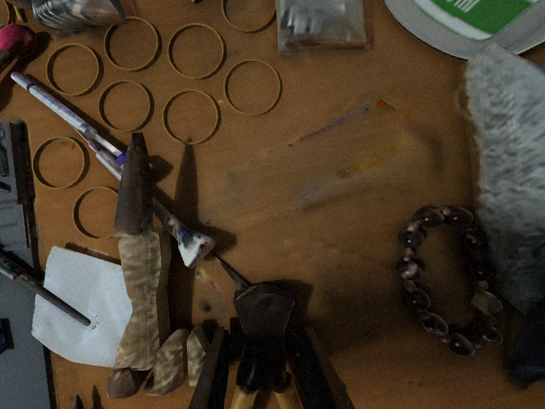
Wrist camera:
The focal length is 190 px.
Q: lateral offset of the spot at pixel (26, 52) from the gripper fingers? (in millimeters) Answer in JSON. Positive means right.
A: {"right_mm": -135}
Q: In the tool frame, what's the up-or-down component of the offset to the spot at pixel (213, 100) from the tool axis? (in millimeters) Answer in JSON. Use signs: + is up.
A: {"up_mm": 134}
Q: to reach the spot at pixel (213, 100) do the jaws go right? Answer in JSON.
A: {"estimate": false}
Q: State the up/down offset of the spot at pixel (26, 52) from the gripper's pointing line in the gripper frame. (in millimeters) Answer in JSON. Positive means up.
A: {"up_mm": 161}
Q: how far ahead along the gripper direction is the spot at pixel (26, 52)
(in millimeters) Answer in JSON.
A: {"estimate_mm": 5}
